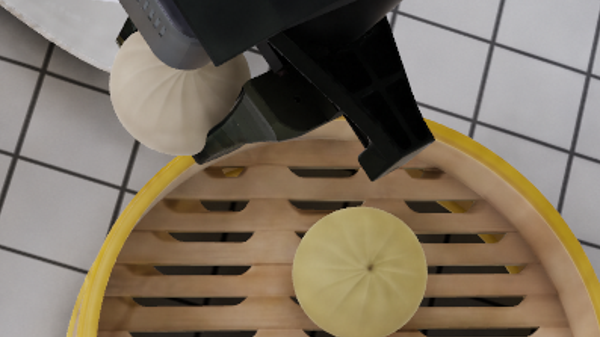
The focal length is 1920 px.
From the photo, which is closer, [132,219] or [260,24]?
[260,24]

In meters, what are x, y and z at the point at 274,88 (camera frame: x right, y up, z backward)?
(-0.009, 0.027, -0.652)

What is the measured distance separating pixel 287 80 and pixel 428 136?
0.052 metres

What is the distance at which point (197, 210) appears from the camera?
796mm

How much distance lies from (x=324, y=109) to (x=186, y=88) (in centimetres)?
5.7

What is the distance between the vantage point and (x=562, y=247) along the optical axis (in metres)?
0.794

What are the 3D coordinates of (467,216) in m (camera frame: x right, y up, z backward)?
(0.072, -0.021, -0.821)

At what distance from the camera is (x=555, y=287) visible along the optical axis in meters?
0.819

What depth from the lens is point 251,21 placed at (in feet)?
1.907

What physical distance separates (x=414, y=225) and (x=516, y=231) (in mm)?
45

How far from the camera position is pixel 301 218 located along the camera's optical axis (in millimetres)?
804

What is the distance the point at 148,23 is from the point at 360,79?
9.5 centimetres

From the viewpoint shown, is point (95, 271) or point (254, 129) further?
point (95, 271)

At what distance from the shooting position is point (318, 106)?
25.91 inches

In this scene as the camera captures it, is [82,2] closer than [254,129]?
No

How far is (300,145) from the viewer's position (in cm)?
81.3

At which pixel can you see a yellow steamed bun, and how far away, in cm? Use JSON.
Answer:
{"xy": [369, 268], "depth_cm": 76.4}

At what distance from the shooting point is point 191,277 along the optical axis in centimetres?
78.7
